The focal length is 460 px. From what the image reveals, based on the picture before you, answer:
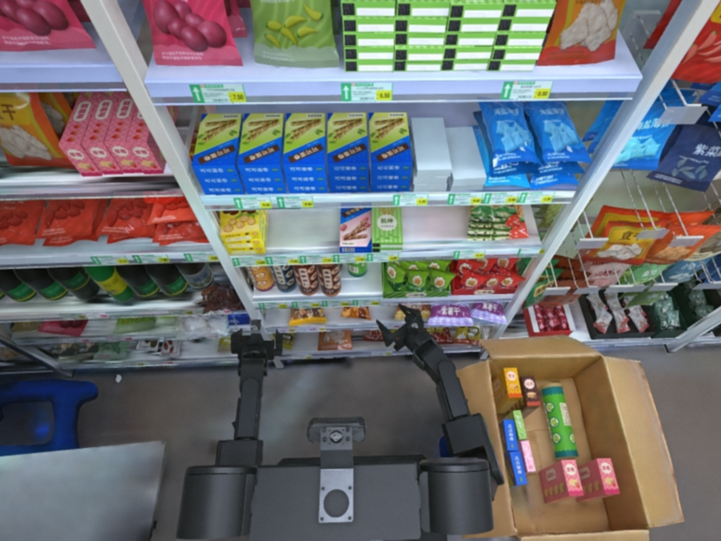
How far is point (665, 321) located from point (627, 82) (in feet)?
4.828

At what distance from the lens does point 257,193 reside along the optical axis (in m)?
1.023

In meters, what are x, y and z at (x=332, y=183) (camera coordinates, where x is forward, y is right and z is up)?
(1.002, -0.059, 0.187)

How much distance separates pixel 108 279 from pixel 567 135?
1.295m

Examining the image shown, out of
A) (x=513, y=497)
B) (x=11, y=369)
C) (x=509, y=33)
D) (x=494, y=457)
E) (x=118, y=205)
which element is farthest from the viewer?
(x=11, y=369)

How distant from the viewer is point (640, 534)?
3.659 feet

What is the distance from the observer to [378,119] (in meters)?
1.013

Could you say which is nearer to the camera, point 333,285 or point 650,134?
point 650,134

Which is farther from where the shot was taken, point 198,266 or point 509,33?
point 198,266

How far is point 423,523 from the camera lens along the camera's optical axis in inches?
29.20

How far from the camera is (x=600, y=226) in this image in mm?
1342

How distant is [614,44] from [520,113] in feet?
0.827

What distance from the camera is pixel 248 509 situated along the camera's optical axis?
0.754 m

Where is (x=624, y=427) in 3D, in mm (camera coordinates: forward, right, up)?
(1248, 736, -437)

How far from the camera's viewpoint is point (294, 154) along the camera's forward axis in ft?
3.154

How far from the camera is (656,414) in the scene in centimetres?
132.1

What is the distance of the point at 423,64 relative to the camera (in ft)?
2.539

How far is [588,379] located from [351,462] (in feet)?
3.314

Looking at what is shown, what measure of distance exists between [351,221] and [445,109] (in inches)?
14.83

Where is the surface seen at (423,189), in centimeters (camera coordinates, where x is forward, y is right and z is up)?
(102.2, 14.0, 18.0)

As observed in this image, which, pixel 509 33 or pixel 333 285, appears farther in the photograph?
pixel 333 285

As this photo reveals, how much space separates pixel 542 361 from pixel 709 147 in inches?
28.09

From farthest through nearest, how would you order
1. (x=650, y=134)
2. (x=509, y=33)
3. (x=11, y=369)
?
(x=11, y=369) → (x=650, y=134) → (x=509, y=33)
